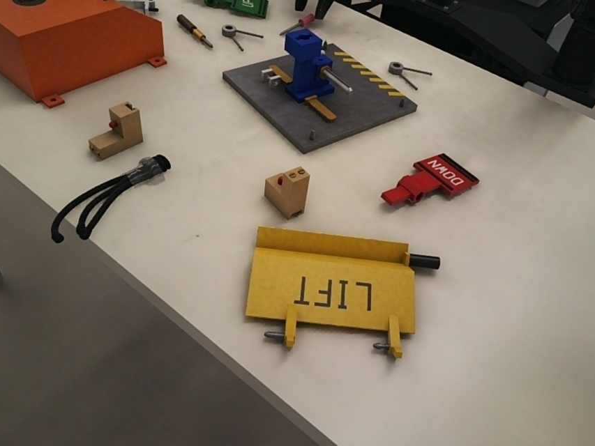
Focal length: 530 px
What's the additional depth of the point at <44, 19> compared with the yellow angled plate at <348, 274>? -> 14.4cm
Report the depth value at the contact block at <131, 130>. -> 65.4cm
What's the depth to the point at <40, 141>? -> 66.0cm
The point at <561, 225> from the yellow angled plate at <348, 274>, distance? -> 31.3cm
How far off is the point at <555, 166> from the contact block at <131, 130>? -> 58.0cm
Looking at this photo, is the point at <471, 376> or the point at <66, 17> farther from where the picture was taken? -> the point at <66, 17>
